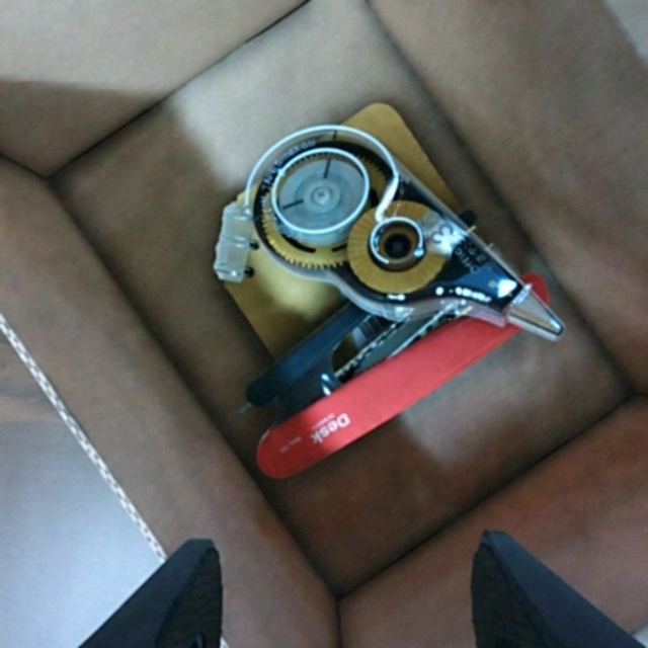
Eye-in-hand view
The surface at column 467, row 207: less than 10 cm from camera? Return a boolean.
False

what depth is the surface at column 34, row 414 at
Around 21.8 cm

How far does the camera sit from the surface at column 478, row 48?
Around 17.0 cm

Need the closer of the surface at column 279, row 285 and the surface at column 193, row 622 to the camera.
The surface at column 193, row 622

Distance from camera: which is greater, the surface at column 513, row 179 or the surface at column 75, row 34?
The surface at column 513, row 179

